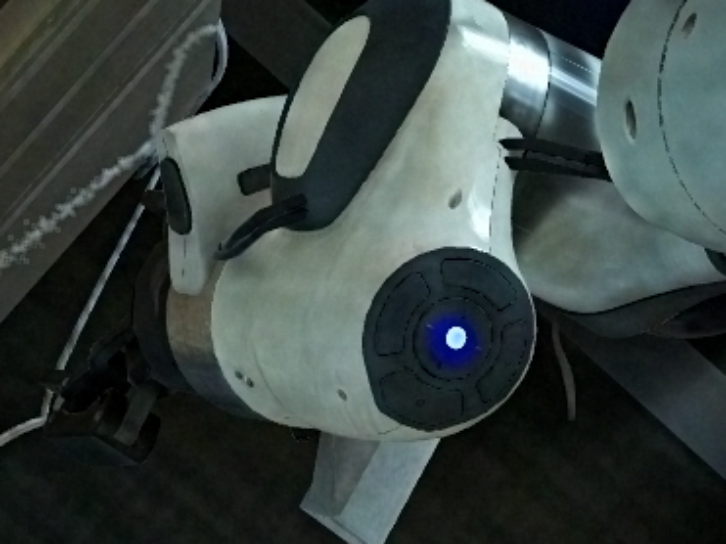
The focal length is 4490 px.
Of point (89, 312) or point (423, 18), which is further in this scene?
point (89, 312)

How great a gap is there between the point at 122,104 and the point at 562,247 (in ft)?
2.015

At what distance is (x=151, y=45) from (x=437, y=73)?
568mm

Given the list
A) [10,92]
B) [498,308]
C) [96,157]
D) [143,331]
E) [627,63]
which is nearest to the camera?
[627,63]

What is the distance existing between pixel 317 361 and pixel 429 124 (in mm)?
100

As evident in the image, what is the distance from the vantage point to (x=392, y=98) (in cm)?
170.9

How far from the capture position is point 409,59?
5.616 ft

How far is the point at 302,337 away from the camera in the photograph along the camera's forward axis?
1.703 meters

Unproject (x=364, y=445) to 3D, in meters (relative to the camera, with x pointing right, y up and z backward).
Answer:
(0.001, -0.072, -1.856)

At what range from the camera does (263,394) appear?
1.771 m

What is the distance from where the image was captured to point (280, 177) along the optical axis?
174.0cm

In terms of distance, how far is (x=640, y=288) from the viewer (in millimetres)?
1757

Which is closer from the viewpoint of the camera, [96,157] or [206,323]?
[206,323]

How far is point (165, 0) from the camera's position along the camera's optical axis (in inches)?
86.35

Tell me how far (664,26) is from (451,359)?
21.5 centimetres

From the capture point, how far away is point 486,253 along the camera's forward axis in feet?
5.525

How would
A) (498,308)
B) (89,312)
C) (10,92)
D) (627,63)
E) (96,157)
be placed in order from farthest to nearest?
(89,312)
(96,157)
(10,92)
(498,308)
(627,63)

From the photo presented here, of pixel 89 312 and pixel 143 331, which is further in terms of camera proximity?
pixel 89 312

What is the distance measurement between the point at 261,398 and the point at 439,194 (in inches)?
5.25

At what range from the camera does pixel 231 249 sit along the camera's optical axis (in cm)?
175.2

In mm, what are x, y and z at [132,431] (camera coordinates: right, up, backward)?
(-97, -67, -1889)

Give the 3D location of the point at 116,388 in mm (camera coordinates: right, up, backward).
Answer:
(-106, -50, -1930)
